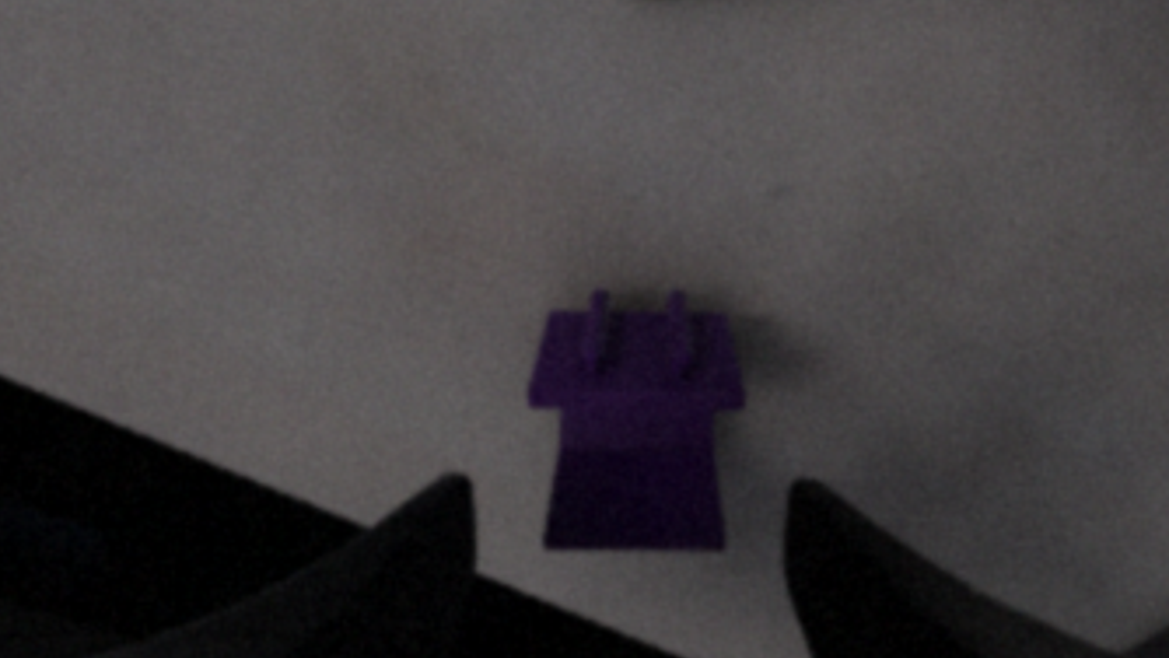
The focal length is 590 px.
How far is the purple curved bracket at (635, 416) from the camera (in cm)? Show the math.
Actual size ~ 5.2 cm
Endpoints: (633, 548), (638, 311)
Size in the image = sqrt((638 - 633)**2 + (548 - 311)**2) = 237 px
Depth = focal length * actual size / size in the image = 590 * 5.2 / 237 = 12.9 cm
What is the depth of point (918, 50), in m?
0.12
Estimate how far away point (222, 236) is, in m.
0.14
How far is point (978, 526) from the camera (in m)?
0.20
